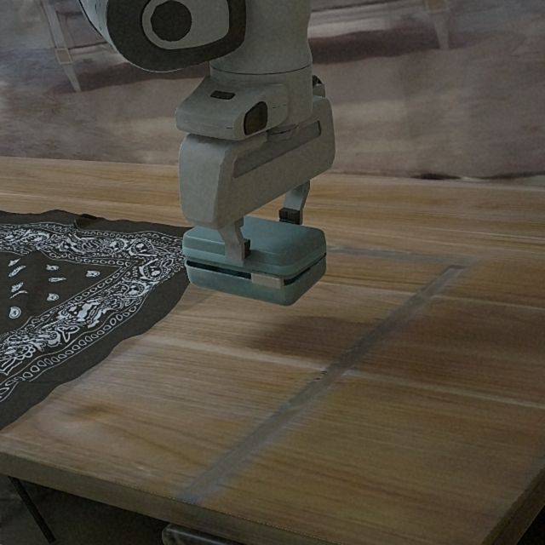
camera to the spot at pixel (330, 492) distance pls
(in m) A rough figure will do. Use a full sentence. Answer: Relative to the camera, the spot at pixel (330, 492) sits at a depth of 0.8 m.
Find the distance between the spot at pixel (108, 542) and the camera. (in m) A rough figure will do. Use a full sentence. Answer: The spot at pixel (108, 542) has a depth from the camera of 2.4 m.
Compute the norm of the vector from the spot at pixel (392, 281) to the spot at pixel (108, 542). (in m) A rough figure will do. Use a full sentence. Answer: The segment joining the spot at pixel (392, 281) and the spot at pixel (108, 542) has a length of 1.4 m.
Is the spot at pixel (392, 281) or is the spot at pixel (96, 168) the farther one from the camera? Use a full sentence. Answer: Comparing how far the spot at pixel (392, 281) and the spot at pixel (96, 168) are from the camera, the farther is the spot at pixel (96, 168).
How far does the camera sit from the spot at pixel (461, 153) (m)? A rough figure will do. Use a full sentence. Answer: The scene depth at the spot at pixel (461, 153) is 1.5 m.
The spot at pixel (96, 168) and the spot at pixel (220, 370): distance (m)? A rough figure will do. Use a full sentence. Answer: The 3D distance between the spot at pixel (96, 168) and the spot at pixel (220, 370) comes to 0.8 m.
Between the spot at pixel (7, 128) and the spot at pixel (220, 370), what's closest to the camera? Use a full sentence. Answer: Between the spot at pixel (7, 128) and the spot at pixel (220, 370), the lens is nearest to the spot at pixel (220, 370).
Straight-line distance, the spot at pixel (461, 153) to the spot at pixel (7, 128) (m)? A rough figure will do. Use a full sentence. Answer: The estimated distance from the spot at pixel (7, 128) to the spot at pixel (461, 153) is 0.8 m.
